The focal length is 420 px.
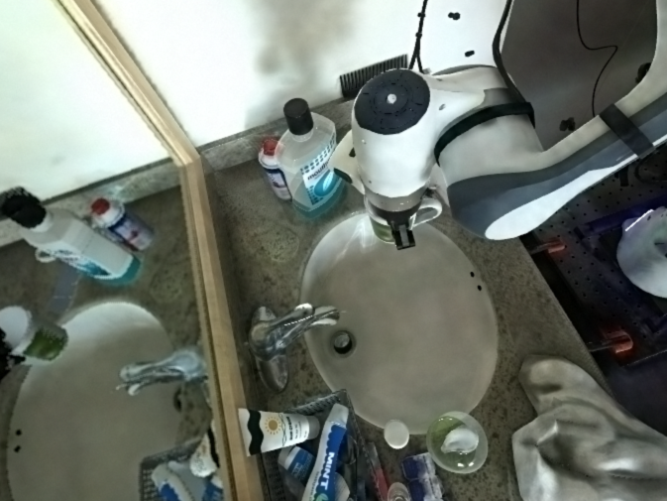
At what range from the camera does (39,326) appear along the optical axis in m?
0.307

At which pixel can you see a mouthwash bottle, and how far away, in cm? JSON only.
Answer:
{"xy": [314, 153], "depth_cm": 71.1}

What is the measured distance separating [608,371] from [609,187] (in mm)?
394

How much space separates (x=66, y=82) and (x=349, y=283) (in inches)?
25.94

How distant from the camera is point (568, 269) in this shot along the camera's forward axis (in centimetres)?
86.5

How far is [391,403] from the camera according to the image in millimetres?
831

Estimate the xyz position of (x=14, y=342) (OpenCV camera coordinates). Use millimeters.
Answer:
(-214, 60, 281)

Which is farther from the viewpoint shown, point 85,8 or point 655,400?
point 655,400

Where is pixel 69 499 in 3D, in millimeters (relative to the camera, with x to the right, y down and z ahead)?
(-178, 165, 294)

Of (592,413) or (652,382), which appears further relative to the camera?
(652,382)

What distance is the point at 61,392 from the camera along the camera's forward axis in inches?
12.30

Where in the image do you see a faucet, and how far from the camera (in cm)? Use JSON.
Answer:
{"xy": [270, 362], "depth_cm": 75.9}

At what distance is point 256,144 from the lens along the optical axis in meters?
0.931

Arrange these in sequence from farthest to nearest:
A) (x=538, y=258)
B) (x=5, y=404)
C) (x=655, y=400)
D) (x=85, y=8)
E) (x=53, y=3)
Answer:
(x=538, y=258) → (x=655, y=400) → (x=85, y=8) → (x=53, y=3) → (x=5, y=404)

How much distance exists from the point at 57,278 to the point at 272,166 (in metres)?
0.508

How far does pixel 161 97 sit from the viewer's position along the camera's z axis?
0.770 m

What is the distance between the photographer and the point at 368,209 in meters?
0.700

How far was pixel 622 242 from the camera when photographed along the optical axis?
0.822 metres

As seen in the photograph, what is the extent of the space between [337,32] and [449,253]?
48.5 cm
